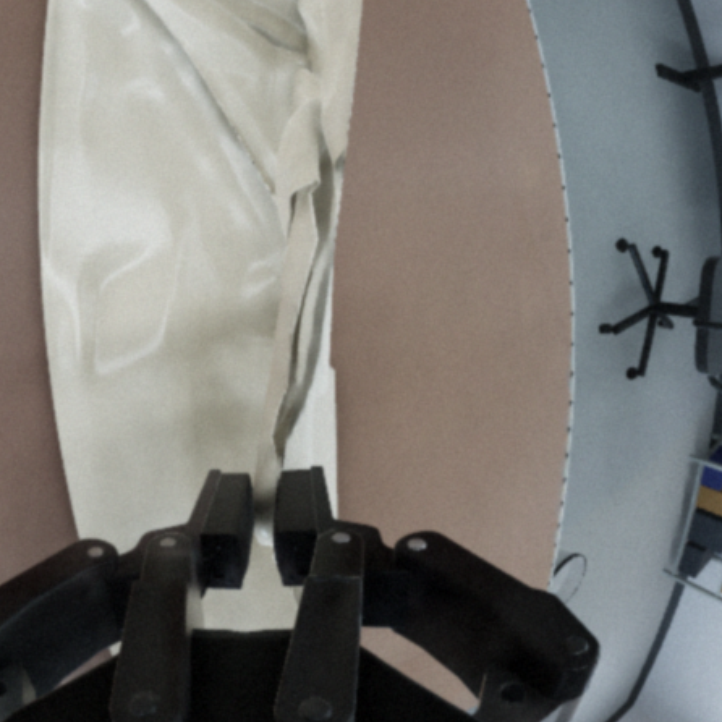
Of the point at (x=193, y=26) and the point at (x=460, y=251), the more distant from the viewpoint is the point at (x=460, y=251).
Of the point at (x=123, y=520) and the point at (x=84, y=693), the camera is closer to the point at (x=84, y=693).
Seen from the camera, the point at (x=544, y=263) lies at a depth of fifty-three centimetres.
